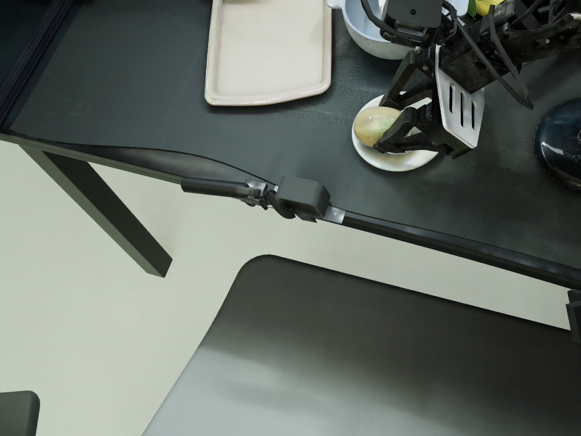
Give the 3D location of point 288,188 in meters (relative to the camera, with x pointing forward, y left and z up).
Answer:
(0.693, 0.002, 0.030)

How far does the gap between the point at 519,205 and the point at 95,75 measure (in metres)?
0.537

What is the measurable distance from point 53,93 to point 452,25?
0.520m

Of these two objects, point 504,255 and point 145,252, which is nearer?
point 504,255

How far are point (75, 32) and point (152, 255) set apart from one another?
0.681 m

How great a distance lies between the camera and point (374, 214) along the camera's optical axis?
0.714 metres

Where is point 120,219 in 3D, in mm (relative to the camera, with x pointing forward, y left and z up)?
(1375, 334, -3)

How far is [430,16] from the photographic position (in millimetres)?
591

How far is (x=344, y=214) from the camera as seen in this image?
72.2cm

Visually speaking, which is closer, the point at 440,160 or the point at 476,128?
the point at 476,128

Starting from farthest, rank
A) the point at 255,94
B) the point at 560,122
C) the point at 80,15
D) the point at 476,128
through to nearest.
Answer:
the point at 80,15
the point at 255,94
the point at 560,122
the point at 476,128

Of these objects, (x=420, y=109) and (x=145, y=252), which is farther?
(x=145, y=252)

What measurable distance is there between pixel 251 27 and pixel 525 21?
1.224 ft

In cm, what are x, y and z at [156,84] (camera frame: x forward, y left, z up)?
(85.4, 16.4, 16.3)

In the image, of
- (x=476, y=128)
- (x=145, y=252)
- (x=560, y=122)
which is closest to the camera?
(x=476, y=128)

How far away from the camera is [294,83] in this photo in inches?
31.82

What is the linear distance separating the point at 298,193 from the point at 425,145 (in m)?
0.131

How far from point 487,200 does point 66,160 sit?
0.756m

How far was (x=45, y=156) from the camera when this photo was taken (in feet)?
3.732

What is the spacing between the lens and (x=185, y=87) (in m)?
0.843

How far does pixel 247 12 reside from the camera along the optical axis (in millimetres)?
874

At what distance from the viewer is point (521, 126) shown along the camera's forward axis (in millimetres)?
726

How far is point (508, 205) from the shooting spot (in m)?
0.689
